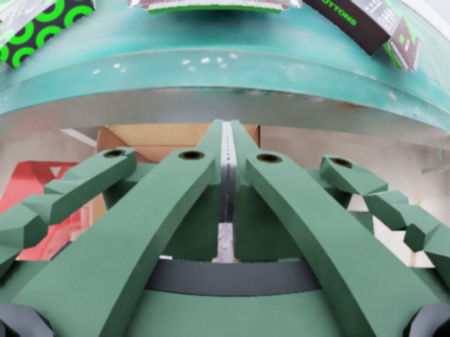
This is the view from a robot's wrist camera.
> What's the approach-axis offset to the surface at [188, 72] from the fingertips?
About 9.5cm.
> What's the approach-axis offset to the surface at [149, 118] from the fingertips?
About 15.2cm.
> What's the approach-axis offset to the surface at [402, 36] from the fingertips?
About 12.2cm.
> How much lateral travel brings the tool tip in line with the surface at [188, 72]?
Left by 3.8cm.
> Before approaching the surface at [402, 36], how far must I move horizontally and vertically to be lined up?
Right by 27.1cm, then up by 14.9cm.
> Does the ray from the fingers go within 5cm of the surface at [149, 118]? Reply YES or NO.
NO.
